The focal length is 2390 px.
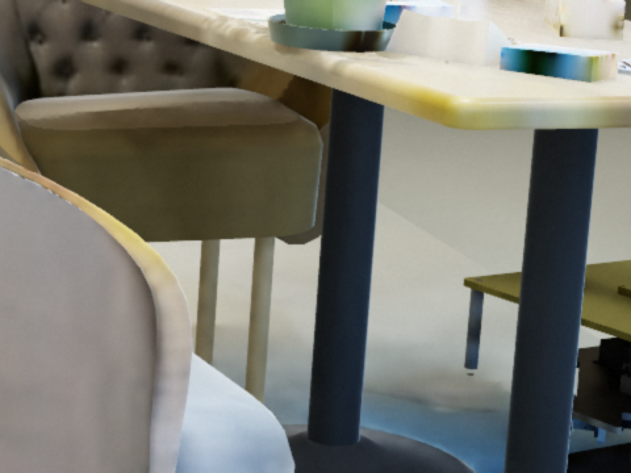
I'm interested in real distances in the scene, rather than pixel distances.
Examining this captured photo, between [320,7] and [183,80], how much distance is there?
121.5 centimetres

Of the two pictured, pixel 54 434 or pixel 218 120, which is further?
pixel 218 120

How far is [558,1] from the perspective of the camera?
9.995 ft

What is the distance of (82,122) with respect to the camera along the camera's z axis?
3.580 meters

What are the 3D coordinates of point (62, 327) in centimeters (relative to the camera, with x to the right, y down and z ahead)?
(-19.4, 7.0, 183.6)

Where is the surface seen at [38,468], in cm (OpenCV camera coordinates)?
(-21.5, 18.0, 185.6)

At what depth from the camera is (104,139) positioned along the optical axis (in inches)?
138.69

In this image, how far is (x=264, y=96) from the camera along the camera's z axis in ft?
12.529

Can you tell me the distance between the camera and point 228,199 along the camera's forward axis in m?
3.570

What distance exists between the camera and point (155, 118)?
3615mm

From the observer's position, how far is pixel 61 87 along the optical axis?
385.6 centimetres

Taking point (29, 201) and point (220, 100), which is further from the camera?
point (220, 100)

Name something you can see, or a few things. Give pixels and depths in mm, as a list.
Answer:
- white leaflet (249, 16): 2988 mm

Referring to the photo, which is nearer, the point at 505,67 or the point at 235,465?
the point at 235,465

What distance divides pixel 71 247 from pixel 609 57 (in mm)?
991

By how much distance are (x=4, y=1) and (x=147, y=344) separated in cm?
203.3

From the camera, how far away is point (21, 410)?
6.048 feet

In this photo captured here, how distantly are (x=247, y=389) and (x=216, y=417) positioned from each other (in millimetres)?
1780
